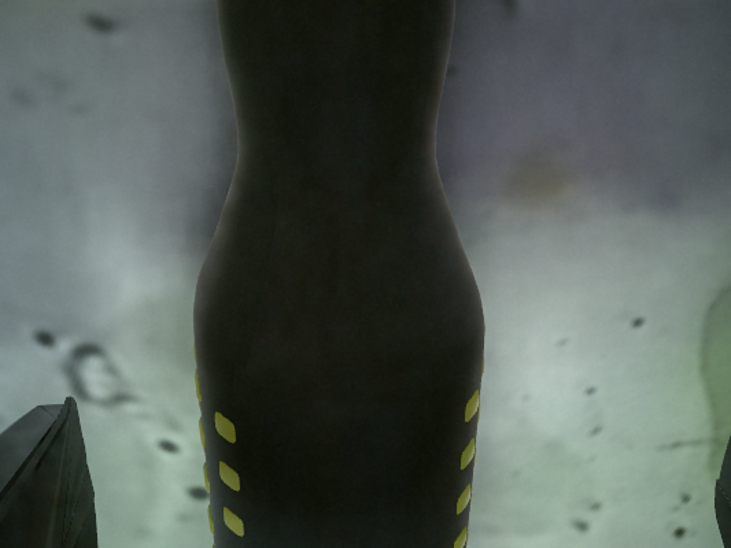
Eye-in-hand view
What is the distance between the camera and the spot at x=527, y=300, in mm? -> Estimated at 118 mm.
What's the camera's distance to the spot at x=708, y=297, in mm? -> It's roughly 123 mm from the lens.
Find the real distance, not the image one, between the spot at x=347, y=289 and the spot at x=527, y=300. Measure in mm. -> They're about 40 mm apart.
